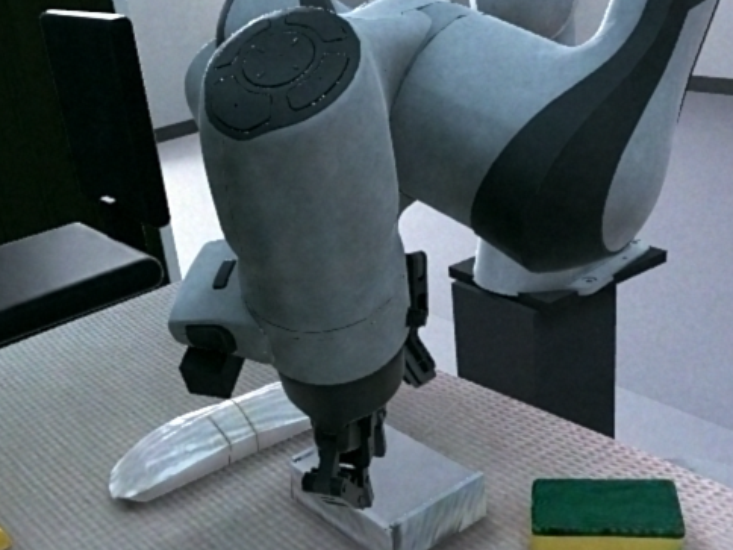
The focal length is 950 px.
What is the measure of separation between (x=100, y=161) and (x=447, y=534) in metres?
1.622

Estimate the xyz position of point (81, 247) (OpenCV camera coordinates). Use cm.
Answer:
(-64.6, -6.2, 213.4)

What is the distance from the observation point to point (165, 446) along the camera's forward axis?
32.25 inches

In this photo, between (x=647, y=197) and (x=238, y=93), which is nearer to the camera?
(x=238, y=93)

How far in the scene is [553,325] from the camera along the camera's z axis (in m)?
1.105

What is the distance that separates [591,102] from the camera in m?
0.405

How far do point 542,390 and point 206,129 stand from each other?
0.795 meters

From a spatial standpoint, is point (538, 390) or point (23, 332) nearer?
point (538, 390)

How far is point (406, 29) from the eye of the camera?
443mm

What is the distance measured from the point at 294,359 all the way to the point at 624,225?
17.7cm

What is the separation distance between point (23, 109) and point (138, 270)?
0.647m

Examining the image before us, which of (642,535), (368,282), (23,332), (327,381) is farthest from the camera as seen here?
(23,332)

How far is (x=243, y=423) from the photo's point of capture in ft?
2.799

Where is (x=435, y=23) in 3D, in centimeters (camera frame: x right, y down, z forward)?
(3.2, -11.8, 45.7)

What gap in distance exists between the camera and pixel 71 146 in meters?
2.236

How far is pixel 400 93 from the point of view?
1.474 feet

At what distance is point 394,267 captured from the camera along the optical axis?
47.5 cm
